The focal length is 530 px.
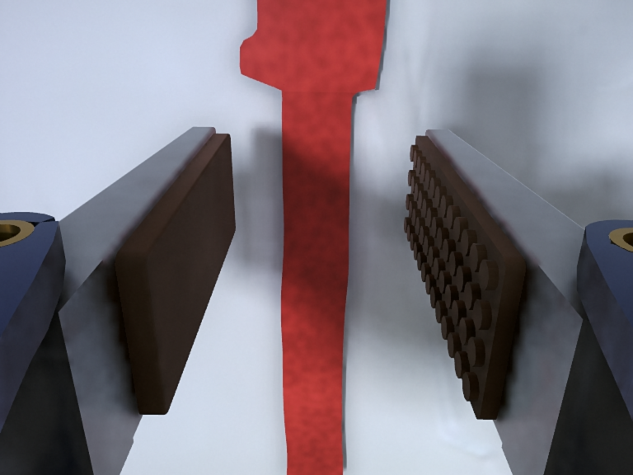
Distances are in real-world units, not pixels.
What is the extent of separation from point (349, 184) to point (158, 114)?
0.049 metres

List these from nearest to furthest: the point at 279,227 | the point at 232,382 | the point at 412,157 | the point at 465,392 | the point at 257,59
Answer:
the point at 465,392
the point at 412,157
the point at 257,59
the point at 279,227
the point at 232,382

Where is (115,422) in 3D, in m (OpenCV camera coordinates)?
(-0.020, 0.018, 0.052)

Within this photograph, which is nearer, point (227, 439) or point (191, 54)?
point (191, 54)

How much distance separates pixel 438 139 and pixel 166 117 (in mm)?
68

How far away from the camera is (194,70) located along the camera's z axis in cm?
12.3

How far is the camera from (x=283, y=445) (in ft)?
0.552

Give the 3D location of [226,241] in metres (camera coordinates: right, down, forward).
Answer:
(-0.016, 0.001, 0.096)

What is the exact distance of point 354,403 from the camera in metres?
0.161

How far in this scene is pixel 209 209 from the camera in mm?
81

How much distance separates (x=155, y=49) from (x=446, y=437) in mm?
139

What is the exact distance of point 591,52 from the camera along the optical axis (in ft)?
0.395

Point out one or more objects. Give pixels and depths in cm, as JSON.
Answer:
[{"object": "red caliper", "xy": [316, 35], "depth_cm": 11.5}]

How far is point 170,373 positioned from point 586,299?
1.72 inches

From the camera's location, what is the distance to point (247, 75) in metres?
0.119

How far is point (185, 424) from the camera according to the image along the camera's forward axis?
165 millimetres

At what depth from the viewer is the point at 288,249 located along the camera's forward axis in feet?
0.446

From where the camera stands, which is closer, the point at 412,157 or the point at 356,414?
the point at 412,157
